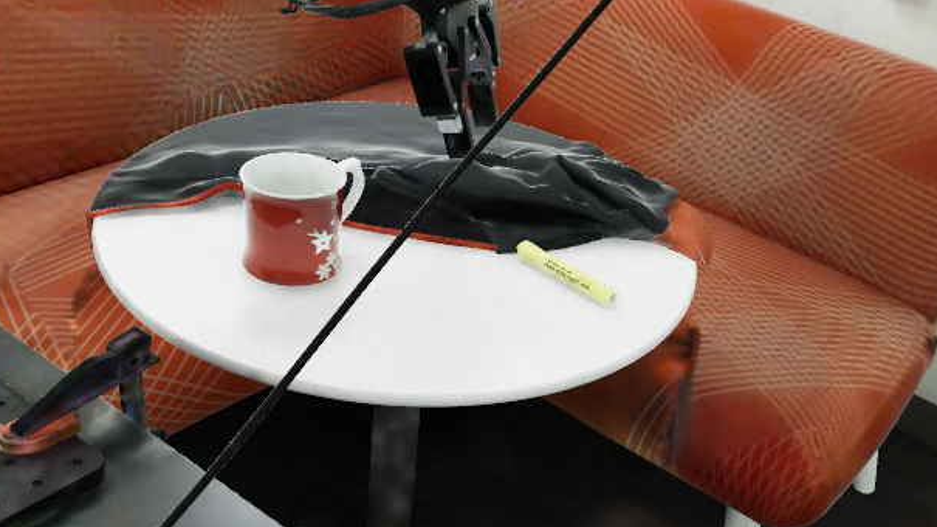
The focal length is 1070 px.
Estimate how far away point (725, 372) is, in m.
1.443
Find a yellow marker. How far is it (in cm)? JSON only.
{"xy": [592, 290], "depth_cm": 102.3}
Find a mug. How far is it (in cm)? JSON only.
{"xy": [313, 208], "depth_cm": 93.5}
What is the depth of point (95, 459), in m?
0.624
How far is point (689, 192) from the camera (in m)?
1.832
